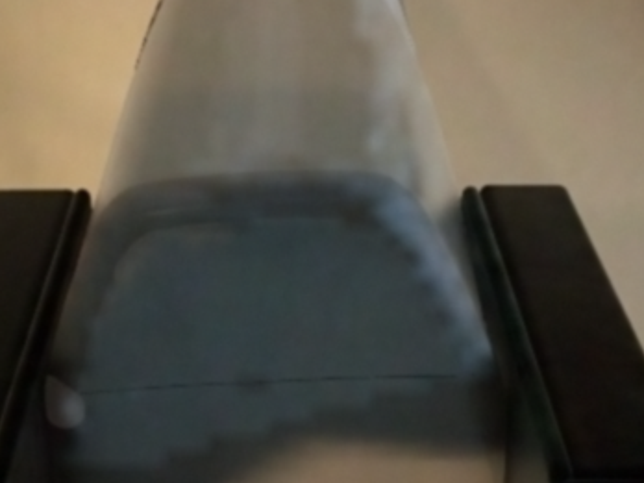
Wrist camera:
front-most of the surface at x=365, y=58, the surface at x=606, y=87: surface at x=365, y=58
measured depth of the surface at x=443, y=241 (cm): 8
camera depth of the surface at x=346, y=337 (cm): 8
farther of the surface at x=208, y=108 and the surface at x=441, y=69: surface at x=441, y=69
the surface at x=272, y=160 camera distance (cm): 7
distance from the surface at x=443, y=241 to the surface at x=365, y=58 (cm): 2
